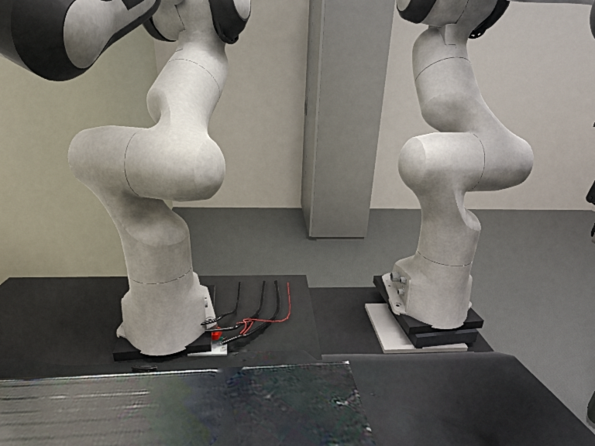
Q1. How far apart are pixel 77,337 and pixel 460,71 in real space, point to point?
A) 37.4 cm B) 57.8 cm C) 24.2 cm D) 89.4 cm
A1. D)

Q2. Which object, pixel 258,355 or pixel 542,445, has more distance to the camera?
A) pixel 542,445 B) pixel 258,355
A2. B)

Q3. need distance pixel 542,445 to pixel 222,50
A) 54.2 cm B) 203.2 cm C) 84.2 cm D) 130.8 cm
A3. C)

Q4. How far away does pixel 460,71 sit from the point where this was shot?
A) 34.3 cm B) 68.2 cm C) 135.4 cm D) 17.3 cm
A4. B)

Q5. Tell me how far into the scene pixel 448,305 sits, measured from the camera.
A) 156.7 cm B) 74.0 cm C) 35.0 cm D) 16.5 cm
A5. B)

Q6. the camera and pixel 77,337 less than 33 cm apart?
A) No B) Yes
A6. A)

